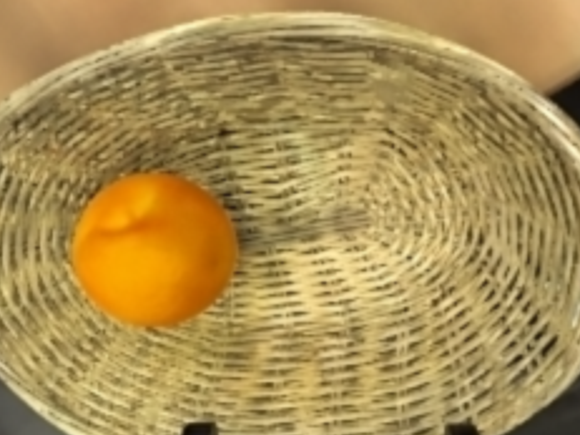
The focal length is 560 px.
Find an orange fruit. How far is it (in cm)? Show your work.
Position in the image: (119, 255)
Endpoints: (73, 250), (238, 250)
Apparent span = 238 - 73 = 165 px
Actual span ≈ 5.6 cm
Distance = focal length × actual span / apparent span = 560 × 5.6 / 165 = 19.0 cm
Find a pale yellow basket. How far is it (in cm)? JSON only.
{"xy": [420, 86], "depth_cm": 16.0}
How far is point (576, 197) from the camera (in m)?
0.156
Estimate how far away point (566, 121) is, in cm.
14.3
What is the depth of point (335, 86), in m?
0.176
